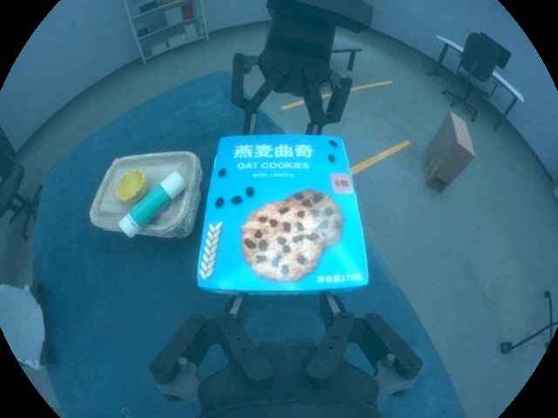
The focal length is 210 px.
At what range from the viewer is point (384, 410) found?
0.159 m

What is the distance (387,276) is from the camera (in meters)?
0.254

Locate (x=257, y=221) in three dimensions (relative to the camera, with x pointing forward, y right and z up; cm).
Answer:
(16.8, -1.7, -1.0)

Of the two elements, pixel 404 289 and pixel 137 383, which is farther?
pixel 404 289

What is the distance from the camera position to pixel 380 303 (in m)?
0.236

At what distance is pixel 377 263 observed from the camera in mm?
263

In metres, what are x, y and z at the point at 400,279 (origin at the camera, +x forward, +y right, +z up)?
(0.921, 0.637, -0.372)

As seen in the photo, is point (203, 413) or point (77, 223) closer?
point (203, 413)

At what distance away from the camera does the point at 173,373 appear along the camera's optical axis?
0.070 m

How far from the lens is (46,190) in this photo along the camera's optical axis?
335 mm

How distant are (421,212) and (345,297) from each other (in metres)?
1.192

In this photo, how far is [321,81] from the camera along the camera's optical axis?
0.199 meters

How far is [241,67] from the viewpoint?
18.1cm

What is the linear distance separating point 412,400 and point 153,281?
1.357ft

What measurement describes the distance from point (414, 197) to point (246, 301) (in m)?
1.367

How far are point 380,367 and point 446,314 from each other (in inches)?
49.54

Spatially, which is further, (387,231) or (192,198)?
(387,231)

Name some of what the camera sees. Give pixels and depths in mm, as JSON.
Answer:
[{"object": "tall rectangular box", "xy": [452, 145], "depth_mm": 913}, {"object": "yellow fluted cup", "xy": [136, 179], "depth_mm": 227}, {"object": "light blue cookie box", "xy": [289, 205], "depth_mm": 175}, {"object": "beige container", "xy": [191, 212], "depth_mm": 244}]
